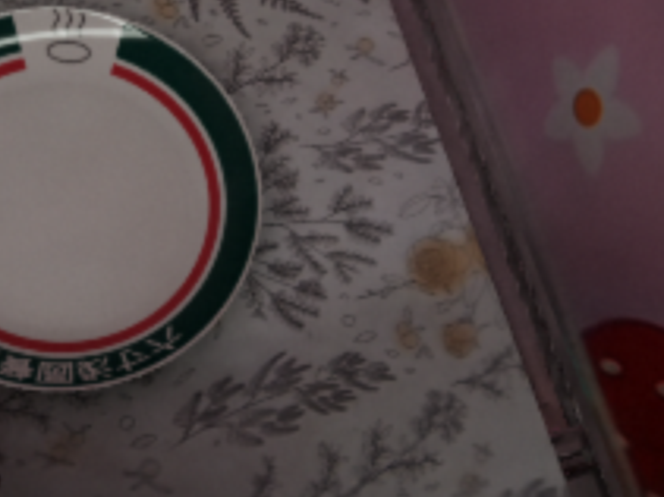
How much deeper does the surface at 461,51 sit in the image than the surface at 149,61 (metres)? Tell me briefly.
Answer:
I'd say 0.135 m.
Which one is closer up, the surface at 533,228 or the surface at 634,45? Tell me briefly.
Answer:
The surface at 634,45.
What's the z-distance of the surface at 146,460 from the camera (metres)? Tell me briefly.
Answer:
The depth is 0.285 m.
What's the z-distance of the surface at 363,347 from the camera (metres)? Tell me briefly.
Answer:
That's 0.334 m.
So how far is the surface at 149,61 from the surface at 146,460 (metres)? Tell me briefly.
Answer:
About 0.190 m, straight-line.
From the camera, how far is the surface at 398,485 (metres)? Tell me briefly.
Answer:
0.321 m, roughly.
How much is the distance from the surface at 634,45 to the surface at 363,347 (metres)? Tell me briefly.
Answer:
About 0.182 m.
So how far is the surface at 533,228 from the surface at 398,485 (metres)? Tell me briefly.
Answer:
About 0.187 m.
